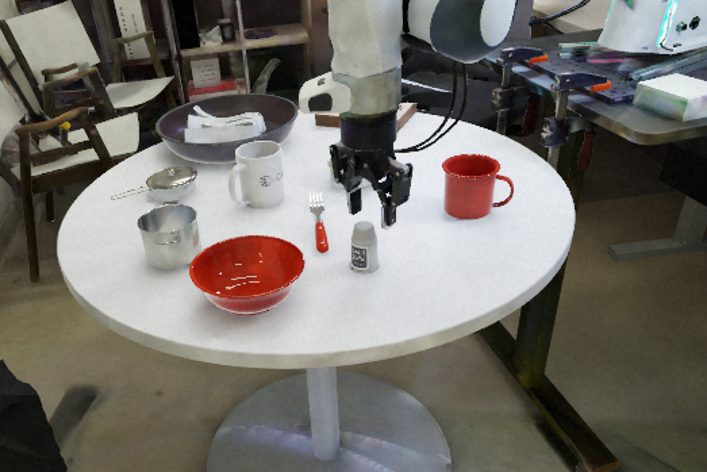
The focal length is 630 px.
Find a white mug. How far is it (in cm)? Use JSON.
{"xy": [269, 185], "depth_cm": 111.7}
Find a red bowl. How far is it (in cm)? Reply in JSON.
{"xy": [219, 273], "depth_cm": 94.0}
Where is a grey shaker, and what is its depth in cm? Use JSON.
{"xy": [365, 230], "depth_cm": 90.8}
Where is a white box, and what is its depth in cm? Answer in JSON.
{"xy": [695, 100], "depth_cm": 99.9}
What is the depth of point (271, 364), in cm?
82.1
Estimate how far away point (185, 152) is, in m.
1.305
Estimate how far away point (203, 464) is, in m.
1.612
